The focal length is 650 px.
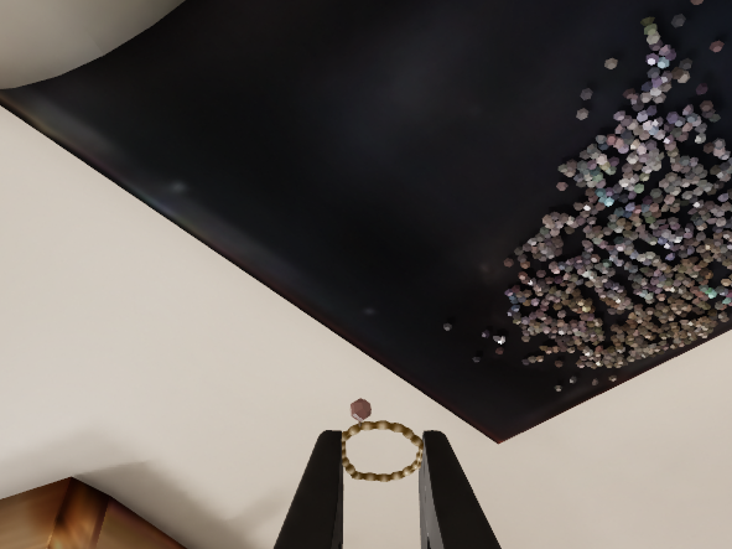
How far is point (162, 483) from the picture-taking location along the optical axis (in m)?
0.194

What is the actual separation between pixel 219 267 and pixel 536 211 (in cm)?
6.4

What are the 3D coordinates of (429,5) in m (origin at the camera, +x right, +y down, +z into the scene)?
(0.009, -0.039, 0.095)

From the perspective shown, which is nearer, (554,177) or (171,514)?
(554,177)

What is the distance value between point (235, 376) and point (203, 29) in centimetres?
8.8

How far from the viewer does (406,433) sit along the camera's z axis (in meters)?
0.099

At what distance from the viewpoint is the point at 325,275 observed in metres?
0.133

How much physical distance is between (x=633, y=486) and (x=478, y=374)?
3.23 inches

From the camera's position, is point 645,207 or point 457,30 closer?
point 457,30

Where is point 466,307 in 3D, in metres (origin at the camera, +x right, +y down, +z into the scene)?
(0.022, 0.007, 0.140)

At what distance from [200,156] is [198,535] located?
0.505ft

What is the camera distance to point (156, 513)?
207mm

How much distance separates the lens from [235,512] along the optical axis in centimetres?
20.8

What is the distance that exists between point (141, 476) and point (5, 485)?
4.1cm

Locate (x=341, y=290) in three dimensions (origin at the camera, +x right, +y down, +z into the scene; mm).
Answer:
(-5, 3, 136)

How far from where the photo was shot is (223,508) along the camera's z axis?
20.6 cm

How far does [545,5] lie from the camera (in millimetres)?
96

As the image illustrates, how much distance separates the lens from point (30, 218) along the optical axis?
0.408 ft

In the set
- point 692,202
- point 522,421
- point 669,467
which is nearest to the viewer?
point 692,202

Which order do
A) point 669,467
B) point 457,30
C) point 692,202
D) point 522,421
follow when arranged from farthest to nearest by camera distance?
point 669,467 → point 522,421 → point 692,202 → point 457,30

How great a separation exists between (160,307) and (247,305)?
0.062 ft

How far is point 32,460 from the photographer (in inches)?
7.24

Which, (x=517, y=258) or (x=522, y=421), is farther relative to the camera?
(x=522, y=421)
